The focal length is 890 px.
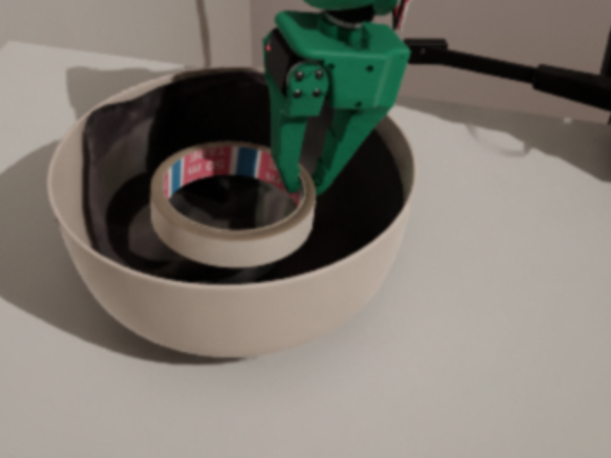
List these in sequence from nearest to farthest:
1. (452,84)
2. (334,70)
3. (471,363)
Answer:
1. (334,70)
2. (471,363)
3. (452,84)

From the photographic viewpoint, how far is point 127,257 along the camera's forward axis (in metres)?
0.521

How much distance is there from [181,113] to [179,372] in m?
0.171

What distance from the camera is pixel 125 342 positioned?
1.653 ft

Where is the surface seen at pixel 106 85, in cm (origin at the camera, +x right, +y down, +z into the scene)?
(-15.9, -11.4, 71.1)

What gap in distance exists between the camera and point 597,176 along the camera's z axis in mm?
627

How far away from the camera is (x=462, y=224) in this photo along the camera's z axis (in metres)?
0.585

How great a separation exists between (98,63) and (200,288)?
1.264 feet

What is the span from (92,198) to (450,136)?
27.8 cm

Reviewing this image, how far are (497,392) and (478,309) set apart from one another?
0.062 m

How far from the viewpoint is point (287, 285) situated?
1.368ft

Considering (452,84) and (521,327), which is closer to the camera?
(521,327)

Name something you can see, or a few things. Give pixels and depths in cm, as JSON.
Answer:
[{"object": "cream bowl", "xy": [155, 318], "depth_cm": 43.9}]

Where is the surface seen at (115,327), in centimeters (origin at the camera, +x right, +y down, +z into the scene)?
(-10.9, 5.6, 51.3)

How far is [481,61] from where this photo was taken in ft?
2.598

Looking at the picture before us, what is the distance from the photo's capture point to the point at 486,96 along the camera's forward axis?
1.484 meters

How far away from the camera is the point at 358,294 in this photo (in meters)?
0.457

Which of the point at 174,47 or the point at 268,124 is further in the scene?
the point at 174,47
